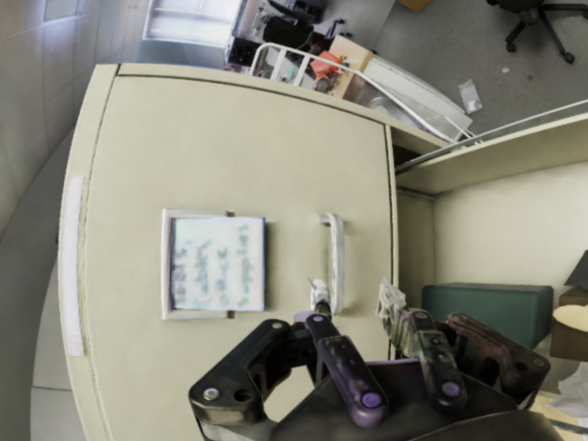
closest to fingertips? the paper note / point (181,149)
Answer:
The paper note is the nearer one.
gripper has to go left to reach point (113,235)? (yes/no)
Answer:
Yes.
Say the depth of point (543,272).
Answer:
Its depth is about 34.7 cm.
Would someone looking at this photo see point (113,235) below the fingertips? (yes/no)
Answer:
No.
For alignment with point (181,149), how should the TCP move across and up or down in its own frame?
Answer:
In the gripper's own frame, pointing the fingers straight at point (181,149) calls for a shift of 13.4 cm to the left and 10.2 cm up.
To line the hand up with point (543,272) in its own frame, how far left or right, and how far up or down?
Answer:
Move the gripper 38.7 cm to the right and 5.1 cm down.
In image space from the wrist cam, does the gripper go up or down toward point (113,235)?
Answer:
Go up.
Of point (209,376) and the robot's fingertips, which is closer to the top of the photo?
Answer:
The robot's fingertips are nearer the top of the photo than point (209,376).
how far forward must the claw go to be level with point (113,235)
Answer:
1.4 cm forward.
